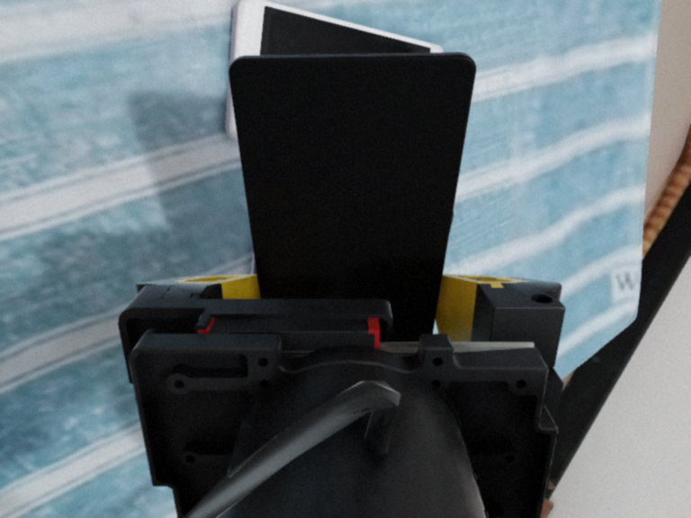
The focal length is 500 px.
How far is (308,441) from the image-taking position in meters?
0.070

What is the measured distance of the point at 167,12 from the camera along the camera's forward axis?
0.253 metres

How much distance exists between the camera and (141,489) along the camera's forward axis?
0.317 meters

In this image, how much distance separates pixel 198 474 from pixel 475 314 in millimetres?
92

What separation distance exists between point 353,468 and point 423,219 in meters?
0.110

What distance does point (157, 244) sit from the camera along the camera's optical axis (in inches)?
11.10

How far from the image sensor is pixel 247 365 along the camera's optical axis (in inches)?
4.52

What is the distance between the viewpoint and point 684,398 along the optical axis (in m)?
1.437

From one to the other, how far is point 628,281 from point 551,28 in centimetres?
34.3

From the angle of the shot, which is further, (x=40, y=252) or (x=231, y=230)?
(x=231, y=230)

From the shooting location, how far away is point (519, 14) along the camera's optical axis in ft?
1.278

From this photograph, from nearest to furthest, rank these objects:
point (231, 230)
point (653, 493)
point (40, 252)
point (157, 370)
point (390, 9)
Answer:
point (157, 370), point (40, 252), point (231, 230), point (390, 9), point (653, 493)

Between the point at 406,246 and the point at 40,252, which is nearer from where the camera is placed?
the point at 406,246

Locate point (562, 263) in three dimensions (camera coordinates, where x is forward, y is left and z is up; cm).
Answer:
(52.0, -22.6, -0.5)

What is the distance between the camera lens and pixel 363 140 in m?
0.162

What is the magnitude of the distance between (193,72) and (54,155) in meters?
0.082

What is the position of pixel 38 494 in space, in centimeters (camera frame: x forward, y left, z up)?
(28.2, 17.3, -13.3)
